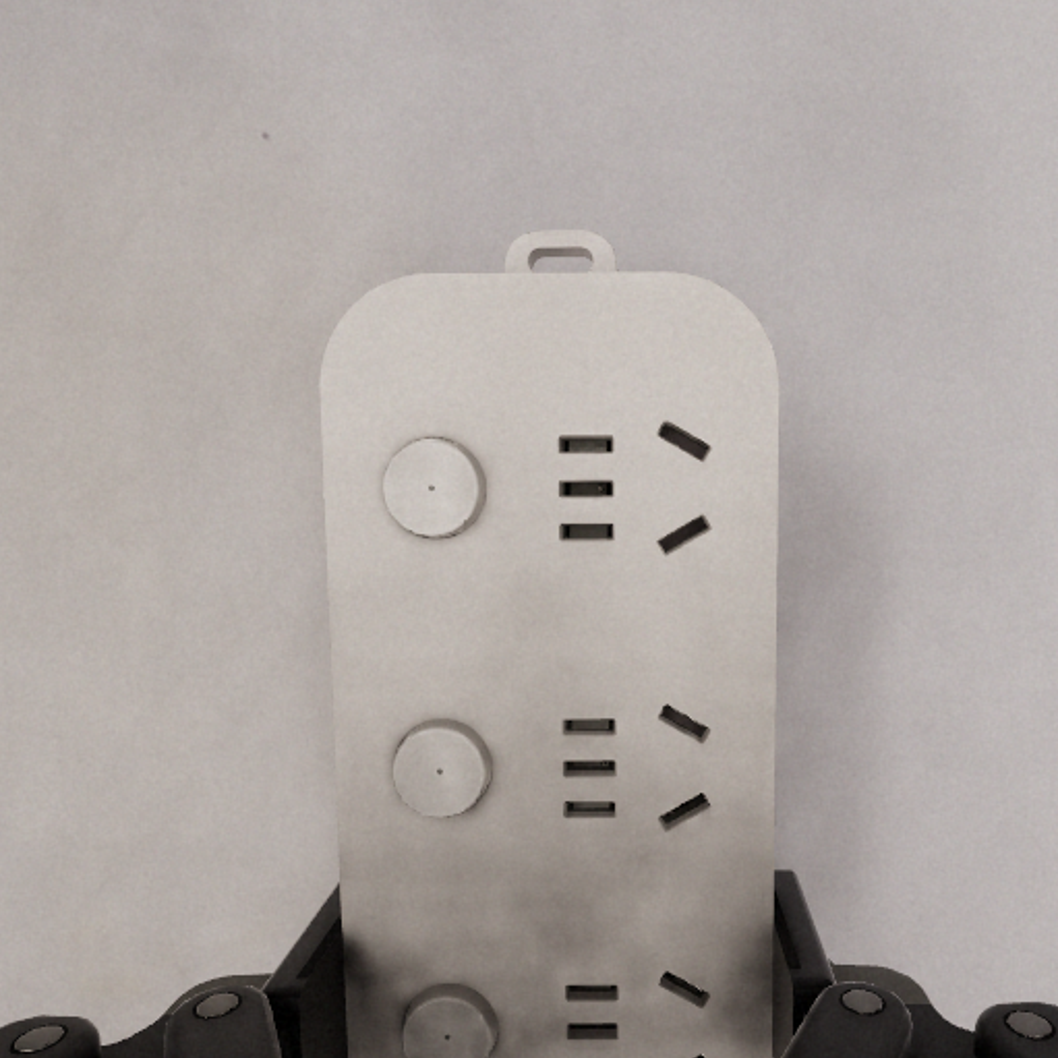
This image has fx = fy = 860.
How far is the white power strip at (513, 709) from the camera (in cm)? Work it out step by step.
Physical span ~ 6.6 cm
Opposite edges: (333, 709), (775, 709)
Span in the image = 775 - 333 = 442 px
Depth = focal length * physical span / span in the image = 860 * 6.6 / 442 = 12.8 cm
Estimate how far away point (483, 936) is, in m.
0.132
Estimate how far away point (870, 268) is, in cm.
22.4
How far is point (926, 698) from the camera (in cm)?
23.6
